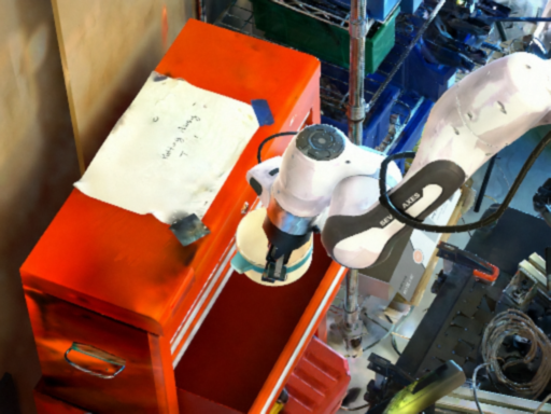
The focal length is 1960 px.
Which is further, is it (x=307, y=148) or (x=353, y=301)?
(x=353, y=301)

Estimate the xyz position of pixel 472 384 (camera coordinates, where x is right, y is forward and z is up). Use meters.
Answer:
(0.311, 3.079, -0.279)

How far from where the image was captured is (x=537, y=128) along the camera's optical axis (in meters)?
4.494

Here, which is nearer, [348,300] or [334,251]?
[334,251]

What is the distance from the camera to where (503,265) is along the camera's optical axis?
131.46 inches

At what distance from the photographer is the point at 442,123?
104.83 inches

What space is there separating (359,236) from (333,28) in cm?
86.8

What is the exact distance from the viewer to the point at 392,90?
3.697m

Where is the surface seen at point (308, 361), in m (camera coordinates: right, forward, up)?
(0.064, 3.843, -0.303)

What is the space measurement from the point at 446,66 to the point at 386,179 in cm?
97.4

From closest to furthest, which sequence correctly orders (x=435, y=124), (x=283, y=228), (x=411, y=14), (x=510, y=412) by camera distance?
(x=435, y=124) → (x=283, y=228) → (x=510, y=412) → (x=411, y=14)

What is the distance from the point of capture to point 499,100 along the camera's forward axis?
8.523 feet

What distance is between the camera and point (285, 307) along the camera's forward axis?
3382 millimetres

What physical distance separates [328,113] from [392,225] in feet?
3.355

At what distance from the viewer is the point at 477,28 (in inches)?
148.08

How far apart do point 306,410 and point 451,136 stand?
1247 mm

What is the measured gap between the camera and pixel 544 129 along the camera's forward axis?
445.8 cm
